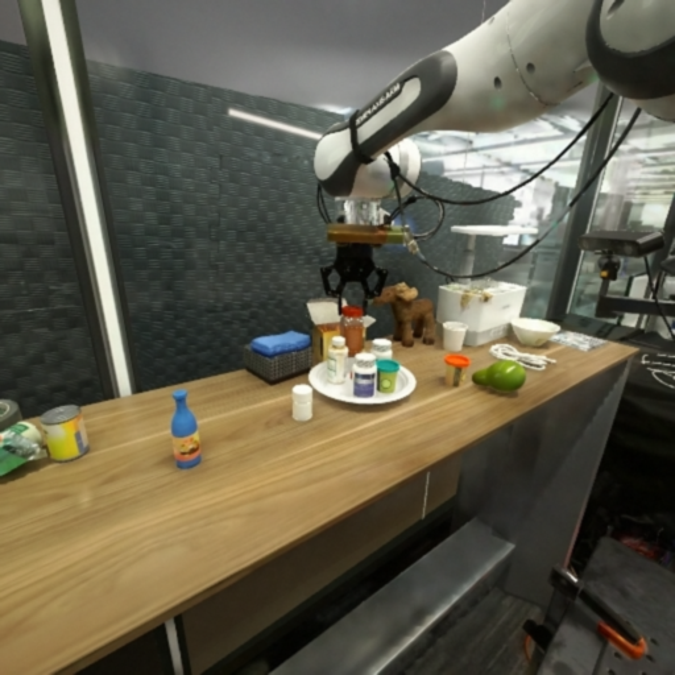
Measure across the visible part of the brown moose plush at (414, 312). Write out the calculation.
Real span ~ 11.8 cm
Endpoints: (394, 325), (432, 302)
Apparent span = sqrt((432 - 394)**2 + (325 - 302)**2) = 44 px
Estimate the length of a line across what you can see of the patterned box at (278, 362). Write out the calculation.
Real span ~ 14.9 cm
Endpoints: (244, 361), (312, 364)
Apparent span = sqrt((312 - 244)**2 + (364 - 361)**2) = 68 px
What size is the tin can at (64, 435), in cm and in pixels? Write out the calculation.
Real span ~ 7.7 cm
Endpoints: (58, 407), (71, 461)
Apparent span = sqrt((71 - 58)**2 + (461 - 407)**2) = 56 px
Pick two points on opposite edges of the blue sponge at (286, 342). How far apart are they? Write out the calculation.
Real span ~ 12.5 cm
Endpoints: (251, 350), (309, 338)
Apparent span = sqrt((309 - 251)**2 + (350 - 338)**2) = 59 px
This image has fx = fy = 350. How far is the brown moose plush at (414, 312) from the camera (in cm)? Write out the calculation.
Depth = focal length * real span / apparent span = 350 * 11.8 / 44 = 93.9 cm
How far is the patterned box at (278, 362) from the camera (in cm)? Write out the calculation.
Depth = focal length * real span / apparent span = 350 * 14.9 / 68 = 76.7 cm
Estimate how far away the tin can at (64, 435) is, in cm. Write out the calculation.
Depth = focal length * real span / apparent span = 350 * 7.7 / 56 = 48.1 cm
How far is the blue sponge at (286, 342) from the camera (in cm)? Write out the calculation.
Depth = focal length * real span / apparent span = 350 * 12.5 / 59 = 74.2 cm
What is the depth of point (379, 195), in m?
0.58
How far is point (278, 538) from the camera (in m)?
0.38
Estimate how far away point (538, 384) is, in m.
0.76
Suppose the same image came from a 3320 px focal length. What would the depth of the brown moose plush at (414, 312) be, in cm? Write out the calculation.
Depth = focal length * real span / apparent span = 3320 * 11.8 / 44 = 890.4 cm
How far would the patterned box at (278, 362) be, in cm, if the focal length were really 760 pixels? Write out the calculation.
Depth = focal length * real span / apparent span = 760 * 14.9 / 68 = 166.5 cm
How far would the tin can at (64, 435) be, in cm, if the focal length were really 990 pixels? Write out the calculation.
Depth = focal length * real span / apparent span = 990 * 7.7 / 56 = 136.1 cm
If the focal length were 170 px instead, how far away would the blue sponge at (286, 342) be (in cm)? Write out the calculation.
Depth = focal length * real span / apparent span = 170 * 12.5 / 59 = 36.0 cm
